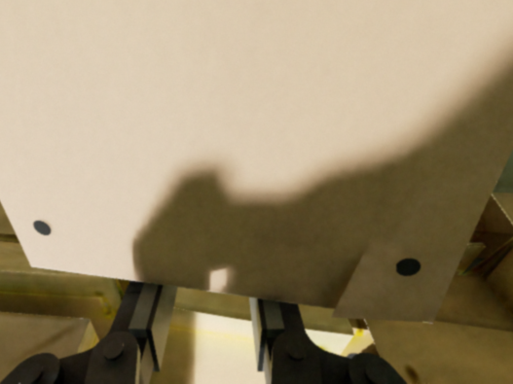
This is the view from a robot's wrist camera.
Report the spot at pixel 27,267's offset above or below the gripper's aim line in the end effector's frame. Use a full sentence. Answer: For the arm to point straight at the spot at pixel 27,267, its up/down shift in the gripper's frame is 43 mm down.
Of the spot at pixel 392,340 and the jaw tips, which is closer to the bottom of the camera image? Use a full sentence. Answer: The spot at pixel 392,340 is nearer the bottom of the camera image than the jaw tips.
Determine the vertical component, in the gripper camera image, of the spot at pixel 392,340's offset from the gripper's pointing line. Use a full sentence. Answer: In the end effector frame, the vertical misalignment between the approach axis and the spot at pixel 392,340 is 67 mm down.
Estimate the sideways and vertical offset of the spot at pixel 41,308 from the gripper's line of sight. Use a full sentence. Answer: The planar move that aligns the end effector with the spot at pixel 41,308 is 125 mm left and 88 mm down.
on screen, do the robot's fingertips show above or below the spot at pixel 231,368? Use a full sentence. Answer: The robot's fingertips appear above the spot at pixel 231,368 in the image.
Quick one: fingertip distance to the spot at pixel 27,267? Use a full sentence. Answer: From the end effector fingertips to the spot at pixel 27,267 it is 133 mm.
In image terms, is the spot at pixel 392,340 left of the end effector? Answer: No
